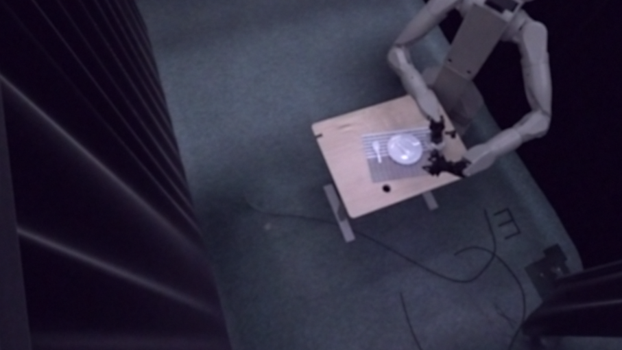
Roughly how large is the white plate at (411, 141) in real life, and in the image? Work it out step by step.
True size: about 20.2 cm
Edge pixels: (392, 136), (416, 160)
Apparent size = sqrt((416 - 392)^2 + (160 - 136)^2) = 34 px
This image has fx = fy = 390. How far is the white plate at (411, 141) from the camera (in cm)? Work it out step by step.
Distance from the camera = focal length * true size / apparent size = 390 * 20.2 / 34 = 231.7 cm
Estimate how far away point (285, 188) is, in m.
2.731
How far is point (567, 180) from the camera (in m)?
2.423
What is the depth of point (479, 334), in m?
2.477
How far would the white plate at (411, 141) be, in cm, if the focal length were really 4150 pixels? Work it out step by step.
Distance from the camera = focal length * true size / apparent size = 4150 * 20.2 / 34 = 2465.6 cm
